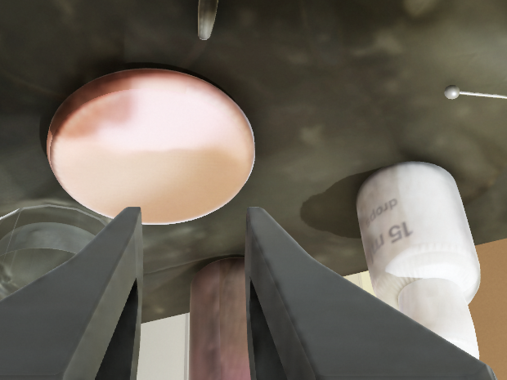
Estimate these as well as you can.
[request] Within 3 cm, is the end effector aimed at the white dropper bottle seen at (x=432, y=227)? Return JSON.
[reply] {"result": false}
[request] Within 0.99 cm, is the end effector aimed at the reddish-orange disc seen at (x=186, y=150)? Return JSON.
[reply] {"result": false}
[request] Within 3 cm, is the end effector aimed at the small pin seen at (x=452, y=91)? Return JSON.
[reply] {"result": false}
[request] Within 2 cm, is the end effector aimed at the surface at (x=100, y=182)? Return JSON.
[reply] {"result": false}
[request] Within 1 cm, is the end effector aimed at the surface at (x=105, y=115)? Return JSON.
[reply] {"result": false}
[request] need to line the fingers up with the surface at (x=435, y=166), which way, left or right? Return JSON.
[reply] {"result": "right"}
